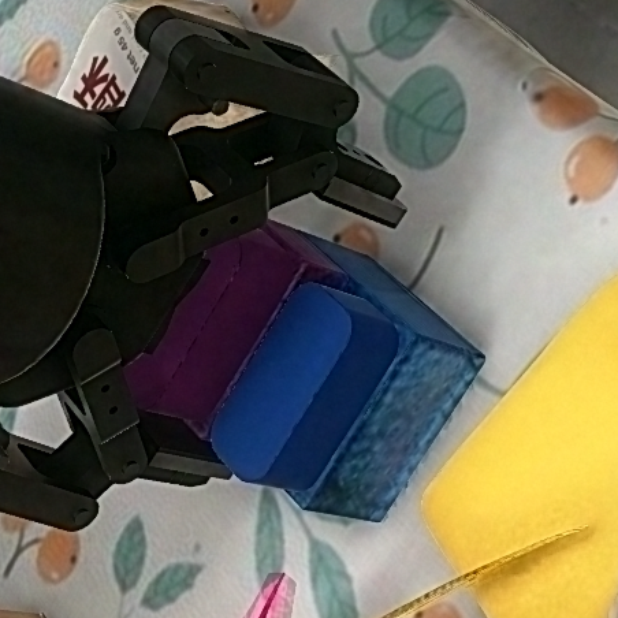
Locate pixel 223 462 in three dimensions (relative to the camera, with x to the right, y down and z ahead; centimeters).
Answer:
(-2.5, 4.6, 49.6)

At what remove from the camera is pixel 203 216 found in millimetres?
425

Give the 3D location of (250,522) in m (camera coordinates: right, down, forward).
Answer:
(-0.019, 0.070, 0.544)

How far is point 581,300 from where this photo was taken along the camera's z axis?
1.560ft

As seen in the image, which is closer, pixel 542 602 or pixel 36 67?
pixel 542 602

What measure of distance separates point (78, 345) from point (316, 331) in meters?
0.07

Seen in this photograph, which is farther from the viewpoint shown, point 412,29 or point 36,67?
point 36,67

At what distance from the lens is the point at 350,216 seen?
1.775 ft

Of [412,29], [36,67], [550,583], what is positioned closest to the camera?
[550,583]

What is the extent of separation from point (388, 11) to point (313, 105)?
0.413 feet

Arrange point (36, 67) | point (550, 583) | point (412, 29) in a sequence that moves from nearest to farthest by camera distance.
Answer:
1. point (550, 583)
2. point (412, 29)
3. point (36, 67)

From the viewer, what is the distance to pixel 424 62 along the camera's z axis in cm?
53.3

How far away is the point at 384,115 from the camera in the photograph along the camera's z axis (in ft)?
1.77

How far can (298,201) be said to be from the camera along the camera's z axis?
0.56 m

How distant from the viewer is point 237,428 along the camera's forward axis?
1.562 feet

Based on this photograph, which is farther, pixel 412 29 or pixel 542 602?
pixel 412 29

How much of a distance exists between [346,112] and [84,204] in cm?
8.6

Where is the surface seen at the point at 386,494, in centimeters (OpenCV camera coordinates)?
(2.3, 5.6, 50.2)

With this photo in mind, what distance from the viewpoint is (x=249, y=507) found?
546mm

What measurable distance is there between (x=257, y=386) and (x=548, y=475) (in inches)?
3.56

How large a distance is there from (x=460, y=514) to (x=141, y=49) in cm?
19.4

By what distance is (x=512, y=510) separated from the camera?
0.44 m

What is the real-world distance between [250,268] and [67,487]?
79 millimetres
